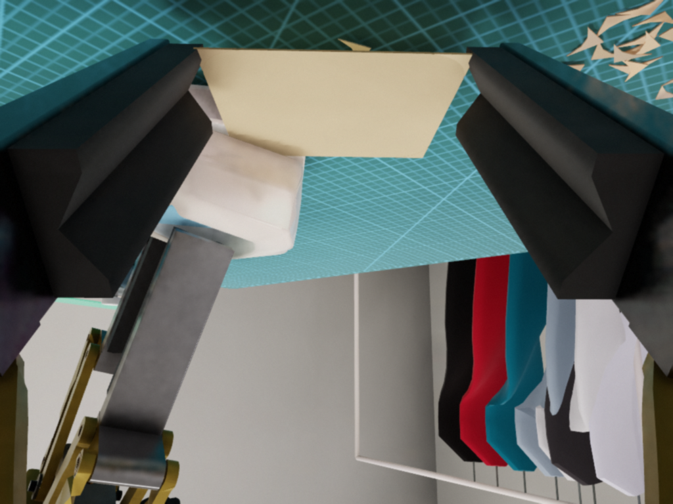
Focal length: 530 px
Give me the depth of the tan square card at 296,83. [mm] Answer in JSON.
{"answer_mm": 124}
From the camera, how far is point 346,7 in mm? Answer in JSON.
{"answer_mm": 120}
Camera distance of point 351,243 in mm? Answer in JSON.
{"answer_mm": 340}
